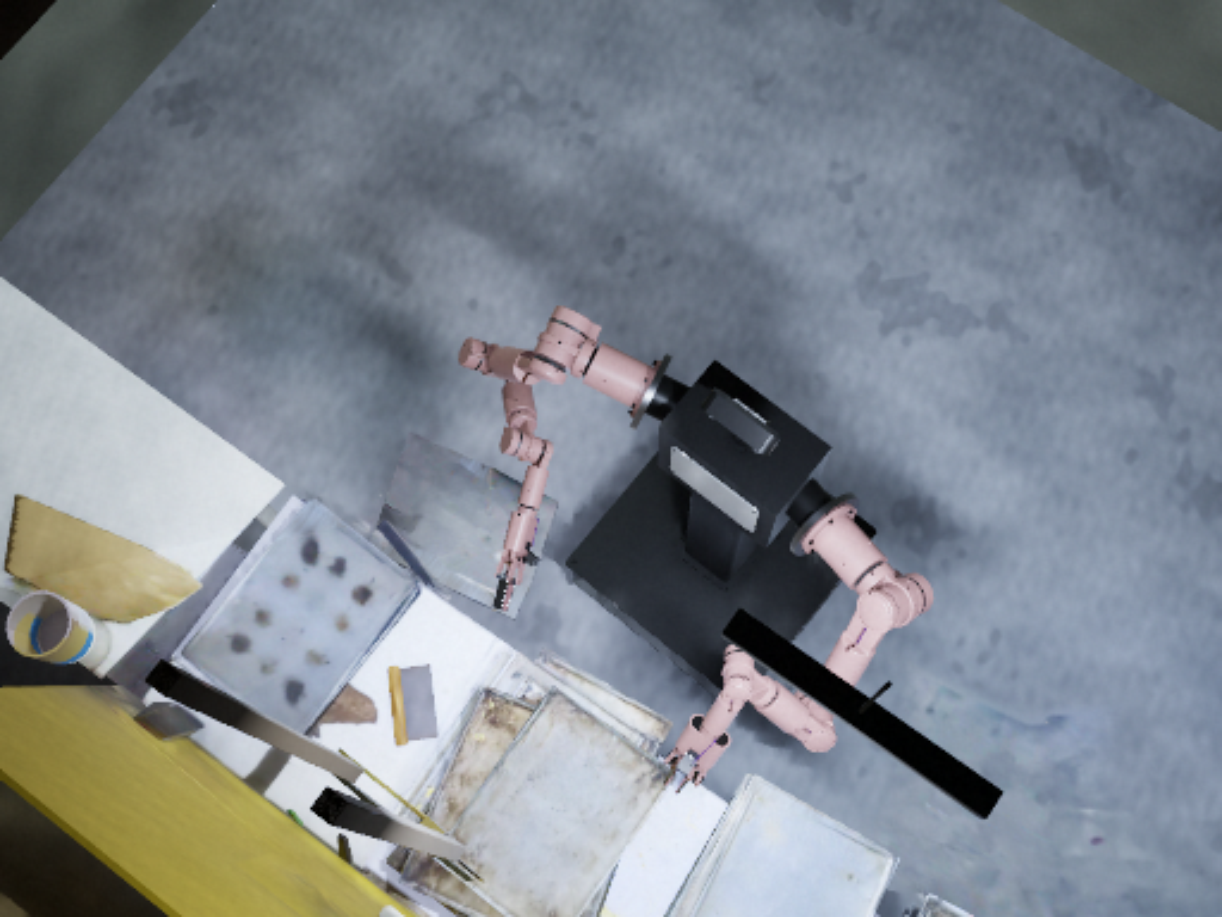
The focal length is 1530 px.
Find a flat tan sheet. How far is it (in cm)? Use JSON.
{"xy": [56, 567], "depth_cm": 337.8}
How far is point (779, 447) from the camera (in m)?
2.981
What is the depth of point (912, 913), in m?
3.028
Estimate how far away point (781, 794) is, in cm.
315.5
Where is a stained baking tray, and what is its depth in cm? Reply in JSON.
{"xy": [488, 746], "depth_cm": 318.1}
